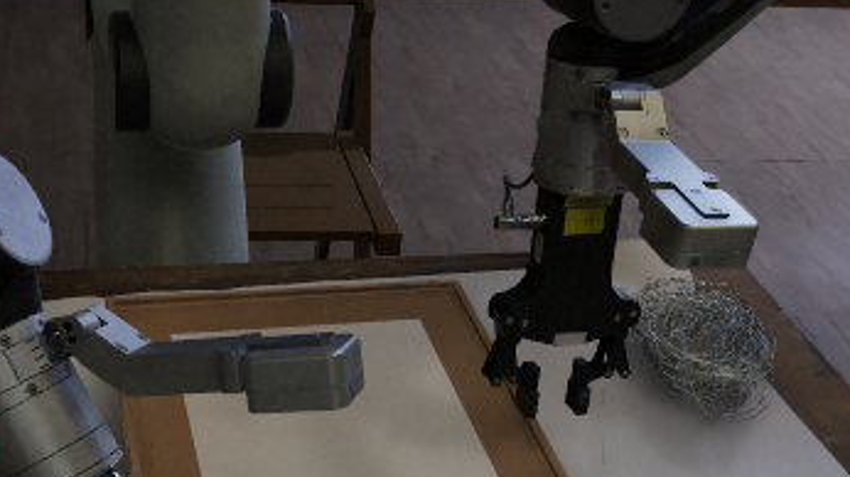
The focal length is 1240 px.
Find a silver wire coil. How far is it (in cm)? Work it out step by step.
Position in the image: (748, 330)
Opposite edges: (646, 282), (753, 390)
Size in pixels = √((753 − 646)² + (390 − 282)²) = 152 px
True size ≈ 11.3 cm
Distance from the camera = focal length × true size / size in pixels = 1240 × 11.3 / 152 = 92.2 cm
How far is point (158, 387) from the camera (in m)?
0.513
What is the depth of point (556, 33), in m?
0.707
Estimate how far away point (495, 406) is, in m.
0.844
